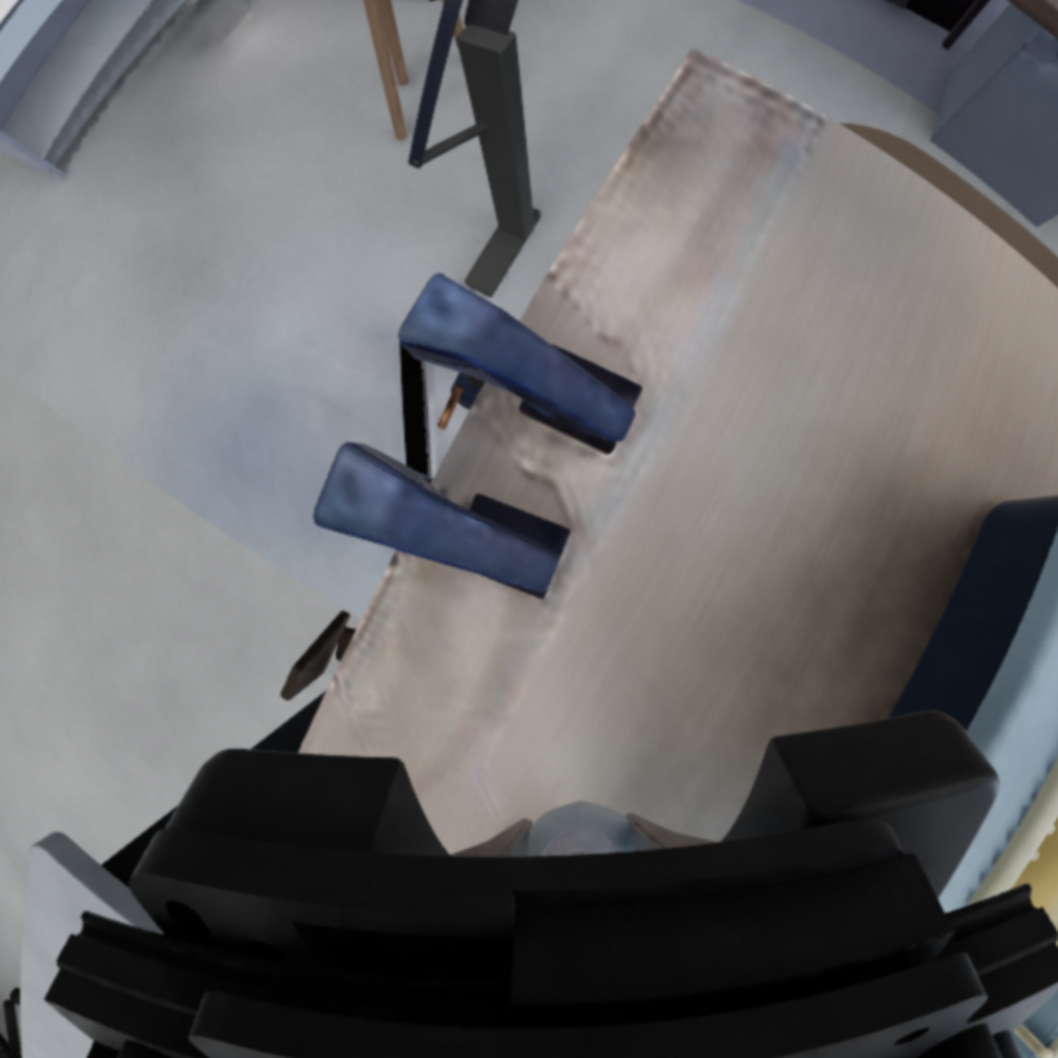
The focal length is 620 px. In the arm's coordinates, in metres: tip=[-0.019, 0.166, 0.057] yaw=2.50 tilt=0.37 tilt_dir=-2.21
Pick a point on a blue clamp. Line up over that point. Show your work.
Blue clamp: at (482, 355)
Spot straight below the gripper: (571, 749)
Offset right in the picture: about -0.018 m
Offset up in the picture: about 0.124 m
Picture right, in the arm's axes = (cos(yaw), sin(yaw)) = (cos(2.50), sin(2.50)) = (-0.801, 0.598)
Picture up, in the arm's axes = (-sin(yaw), cos(yaw)) = (-0.598, -0.801)
Move = offset right * picture right + offset up * picture up = -0.018 * (-0.801, 0.598) + 0.124 * (-0.598, -0.801) = (-0.060, -0.110) m
New position = tip + move = (-0.019, 0.166) + (-0.060, -0.110) = (-0.079, 0.056) m
Length of the move = sqrt((-0.060)^2 + (-0.110)^2) = 0.125 m
Lined up to begin with (within 0.02 m)? 0.125 >= 0.02, so no
